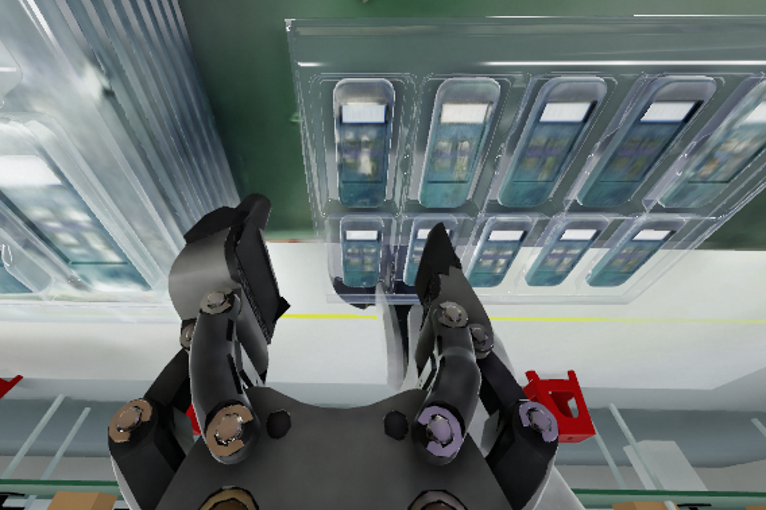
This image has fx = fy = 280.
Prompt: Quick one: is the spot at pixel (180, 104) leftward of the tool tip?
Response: yes

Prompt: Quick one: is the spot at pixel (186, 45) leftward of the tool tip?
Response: yes

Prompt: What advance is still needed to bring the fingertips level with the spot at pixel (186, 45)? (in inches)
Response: 7.1 inches

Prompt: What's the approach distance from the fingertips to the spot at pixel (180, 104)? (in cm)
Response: 12.9 centimeters

